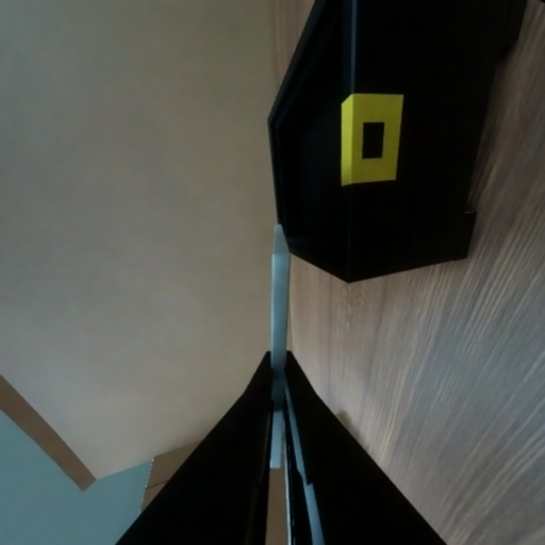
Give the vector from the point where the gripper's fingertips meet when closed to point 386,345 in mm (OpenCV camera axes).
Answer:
(127, 37, 109)

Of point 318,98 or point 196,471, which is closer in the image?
point 196,471

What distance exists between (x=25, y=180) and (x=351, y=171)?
21.76 inches

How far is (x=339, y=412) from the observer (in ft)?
1.18

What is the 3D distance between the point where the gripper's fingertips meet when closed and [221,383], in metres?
0.66

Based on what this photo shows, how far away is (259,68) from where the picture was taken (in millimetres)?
341

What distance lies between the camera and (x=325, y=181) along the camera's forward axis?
5.85 inches

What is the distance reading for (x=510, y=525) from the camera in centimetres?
12.1

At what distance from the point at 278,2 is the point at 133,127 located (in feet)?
1.08

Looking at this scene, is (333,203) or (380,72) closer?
(380,72)

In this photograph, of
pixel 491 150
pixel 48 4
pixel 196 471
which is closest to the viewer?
pixel 196 471

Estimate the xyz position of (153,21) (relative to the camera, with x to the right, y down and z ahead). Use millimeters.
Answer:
(-193, -408, 287)

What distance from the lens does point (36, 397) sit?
47.7cm

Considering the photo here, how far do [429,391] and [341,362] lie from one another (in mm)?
162

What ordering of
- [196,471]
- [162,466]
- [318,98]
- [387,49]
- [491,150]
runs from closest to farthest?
1. [196,471]
2. [387,49]
3. [491,150]
4. [318,98]
5. [162,466]

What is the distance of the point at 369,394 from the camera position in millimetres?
249

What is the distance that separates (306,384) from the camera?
0.06m

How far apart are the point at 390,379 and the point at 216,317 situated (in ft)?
1.45

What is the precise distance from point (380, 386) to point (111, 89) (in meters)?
0.62

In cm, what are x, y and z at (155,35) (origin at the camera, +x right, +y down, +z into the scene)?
(-19.4, -39.4, 29.3)

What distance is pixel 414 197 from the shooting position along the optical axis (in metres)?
0.10

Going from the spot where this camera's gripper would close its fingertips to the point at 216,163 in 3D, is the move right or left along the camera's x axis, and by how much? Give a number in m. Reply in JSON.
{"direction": "left", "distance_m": 0.124}

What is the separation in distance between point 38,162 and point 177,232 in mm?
241

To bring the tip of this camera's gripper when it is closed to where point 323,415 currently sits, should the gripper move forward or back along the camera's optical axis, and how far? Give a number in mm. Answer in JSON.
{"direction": "back", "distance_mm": 45}

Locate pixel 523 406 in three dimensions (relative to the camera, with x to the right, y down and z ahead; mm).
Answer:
(149, 80, 105)

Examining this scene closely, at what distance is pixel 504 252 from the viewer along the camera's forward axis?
0.333 ft
